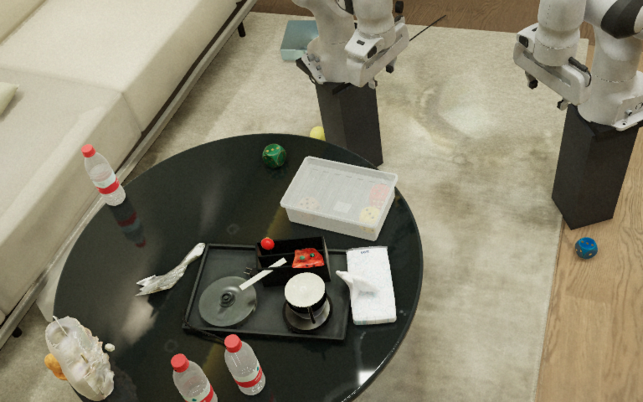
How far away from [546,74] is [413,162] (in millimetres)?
991

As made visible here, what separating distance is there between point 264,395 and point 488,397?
0.685 meters

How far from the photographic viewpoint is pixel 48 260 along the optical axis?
213.3cm

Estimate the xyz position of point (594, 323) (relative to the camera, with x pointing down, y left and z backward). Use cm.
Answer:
(35.1, -78.3, -194.1)

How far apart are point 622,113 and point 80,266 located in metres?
1.496

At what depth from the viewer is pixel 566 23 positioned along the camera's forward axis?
132.9 cm

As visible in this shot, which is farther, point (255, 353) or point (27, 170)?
point (27, 170)

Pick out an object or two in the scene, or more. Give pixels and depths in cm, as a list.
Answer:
- translucent box lid (363, 193): 174.2 cm
- crumpled white wrapper (172, 278): 171.8 cm
- green die (270, 155): 189.4 cm
- white plastic bag (84, 367): 143.8 cm
- black cup (306, 303): 150.8 cm
- white tissue pack (375, 293): 157.6 cm

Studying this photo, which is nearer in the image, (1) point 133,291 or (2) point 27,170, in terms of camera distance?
(1) point 133,291

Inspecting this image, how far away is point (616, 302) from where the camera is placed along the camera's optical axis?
1.974 metres

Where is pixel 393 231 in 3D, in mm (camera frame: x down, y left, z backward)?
(78, -182, -1725)

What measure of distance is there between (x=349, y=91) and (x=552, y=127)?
0.820 metres

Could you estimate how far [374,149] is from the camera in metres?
2.371

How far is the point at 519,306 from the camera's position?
6.565 feet

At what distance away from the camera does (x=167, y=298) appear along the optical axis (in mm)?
1689

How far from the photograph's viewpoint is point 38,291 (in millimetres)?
2122

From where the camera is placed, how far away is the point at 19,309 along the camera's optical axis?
2.068 m

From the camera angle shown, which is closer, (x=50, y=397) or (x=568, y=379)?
(x=568, y=379)
